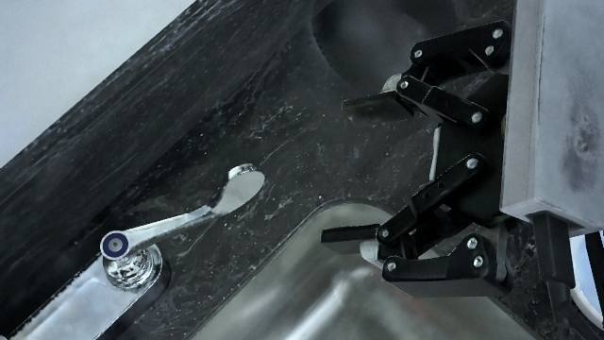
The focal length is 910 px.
Q1. depth from camera for the faucet handle at pixel (233, 193)
Roughly is fine. Tell me briefly.
A1. Its depth is about 56 centimeters.

Q2. The spot at pixel (590, 59) — depth? Roughly is fine. Tell me briefly.
A2. Around 35 centimeters.

Q3. Can you tell how much farther the camera is from the spot at pixel (298, 324) than from the spot at pixel (582, 331)? Roughly is fine. Tell me briefly.
A3. 44 centimeters, approximately.

Q4. For the spot at pixel (425, 246) and the spot at pixel (209, 264), which is farther from the camera? Tell me briefly.
A4. Farther: the spot at pixel (209, 264)

Q5. is the spot at pixel (477, 84) closer than 48 centimeters to the camera
A5. no

Q6. Depth estimate for the spot at pixel (201, 100), please. Roughly is fine. Tell me briefly.
A6. 66 centimeters or so.

Q7. Estimate how far the faucet handle at pixel (233, 193) lies from the spot at pixel (425, 246) in the physical scene. Roughly is fine. Tell me briefly.
A7. It comes to 14 centimeters.

